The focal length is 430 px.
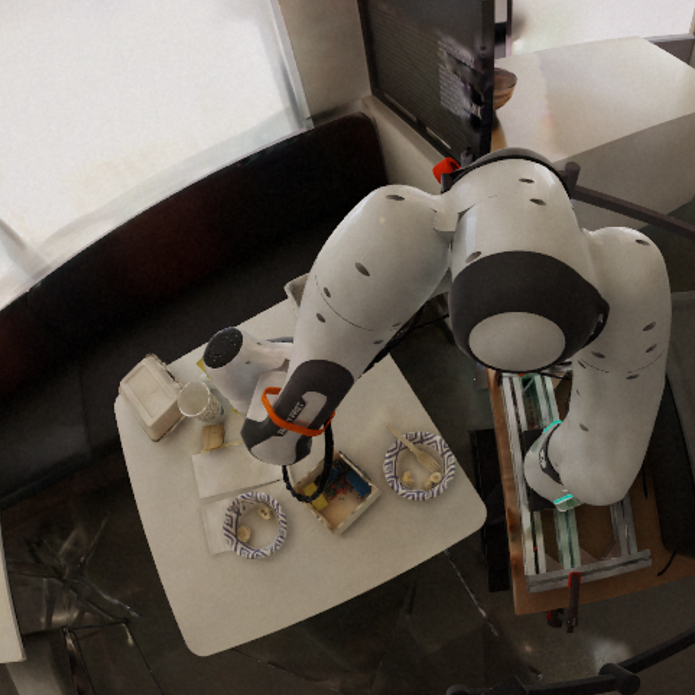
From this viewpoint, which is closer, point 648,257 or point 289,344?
point 648,257

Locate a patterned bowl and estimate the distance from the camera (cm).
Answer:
[249, 516], 91.5 cm

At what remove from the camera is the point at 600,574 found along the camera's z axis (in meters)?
0.667

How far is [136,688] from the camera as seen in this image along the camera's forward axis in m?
1.331

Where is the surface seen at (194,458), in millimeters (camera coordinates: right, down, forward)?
(-384, 278, 1005)

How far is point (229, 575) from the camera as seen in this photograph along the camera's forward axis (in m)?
0.859

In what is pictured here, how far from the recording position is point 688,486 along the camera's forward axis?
1.854ft

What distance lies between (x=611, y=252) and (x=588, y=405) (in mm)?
194

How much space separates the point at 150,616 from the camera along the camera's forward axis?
4.895 ft

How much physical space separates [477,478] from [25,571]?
1.873 m

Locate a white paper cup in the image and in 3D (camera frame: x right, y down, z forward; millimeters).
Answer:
(188, 403), at (-389, 138, 996)

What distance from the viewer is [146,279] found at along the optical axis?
151.2 centimetres

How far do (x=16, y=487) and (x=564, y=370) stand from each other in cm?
200.3

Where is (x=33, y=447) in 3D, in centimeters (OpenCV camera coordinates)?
(-130.7, 41.5, 142.6)

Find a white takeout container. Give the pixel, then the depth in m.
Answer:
(153,386), 1.041 m

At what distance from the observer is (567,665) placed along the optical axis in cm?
112.4

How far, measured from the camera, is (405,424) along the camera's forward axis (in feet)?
3.137

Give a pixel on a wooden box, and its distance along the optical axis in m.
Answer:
(338, 520), 0.874 m

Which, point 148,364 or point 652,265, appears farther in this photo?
point 148,364

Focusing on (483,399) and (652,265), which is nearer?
(652,265)

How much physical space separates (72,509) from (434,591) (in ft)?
5.834
